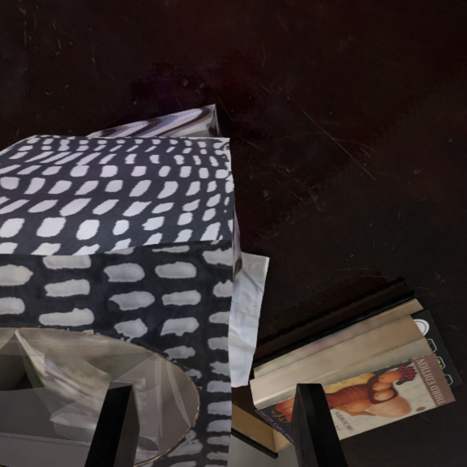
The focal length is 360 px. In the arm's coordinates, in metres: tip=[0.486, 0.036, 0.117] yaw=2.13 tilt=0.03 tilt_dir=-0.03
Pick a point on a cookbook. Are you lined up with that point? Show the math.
Cookbook: at (364, 373)
Spot straight below the gripper: (216, 265)
Error right in the picture ~ 0.163 m
Error up in the picture ~ -0.221 m
Picture right, in the arm's axes = (cos(yaw), sin(yaw)) = (cos(2.13), sin(2.13)) = (-0.531, 0.848)
Picture up, in the arm's axes = (-sin(yaw), cos(yaw)) = (-0.848, -0.531)
Move = error right * picture right + error up * picture up = 0.163 * (-0.531, 0.848) + (-0.221) * (-0.848, -0.531) = (0.101, 0.256) m
New position = tip + move = (0.486, 0.036) + (0.101, 0.256) = (0.587, 0.292) m
Distance to move = sqrt(0.101**2 + 0.256**2) = 0.275 m
Lined up (within 0.02 m)? 0.275 >= 0.02, so no
